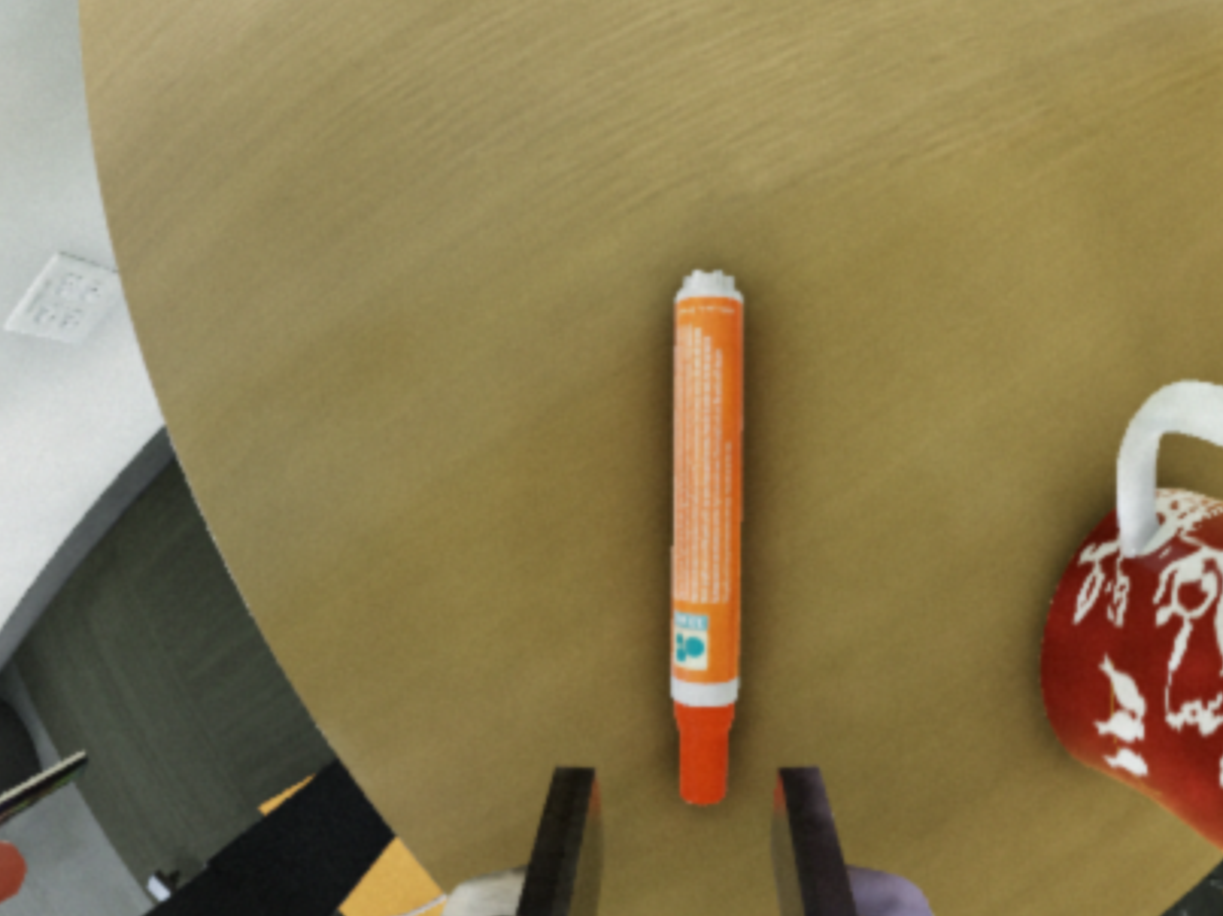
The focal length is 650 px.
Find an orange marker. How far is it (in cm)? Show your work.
Location: (696, 617)
Opposite edges: (704, 706), (709, 273)
Size in the image = √((709 - 704)² + (706 - 273)²) = 433 px
Actual size ≈ 10.3 cm
Depth = focal length · actual size / size in the image = 650 · 10.3 / 433 = 15.5 cm
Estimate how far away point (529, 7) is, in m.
0.164
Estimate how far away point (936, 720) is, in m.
0.166
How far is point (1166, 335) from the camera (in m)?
0.164
